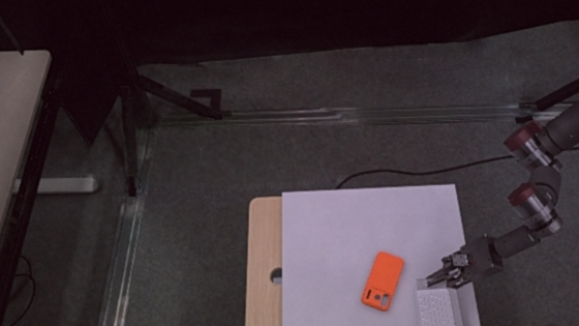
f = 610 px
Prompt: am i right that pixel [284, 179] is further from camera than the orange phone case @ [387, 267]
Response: yes

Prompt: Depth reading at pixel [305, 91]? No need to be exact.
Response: approximately 279 centimeters

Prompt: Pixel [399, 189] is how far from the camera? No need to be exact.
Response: approximately 174 centimeters

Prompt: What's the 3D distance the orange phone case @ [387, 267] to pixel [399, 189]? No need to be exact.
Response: approximately 25 centimeters

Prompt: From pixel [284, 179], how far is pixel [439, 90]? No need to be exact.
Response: approximately 83 centimeters

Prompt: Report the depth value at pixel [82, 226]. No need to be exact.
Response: approximately 251 centimeters

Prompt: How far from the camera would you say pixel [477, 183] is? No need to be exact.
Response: approximately 247 centimeters

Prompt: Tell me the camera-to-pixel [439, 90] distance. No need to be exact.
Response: approximately 274 centimeters

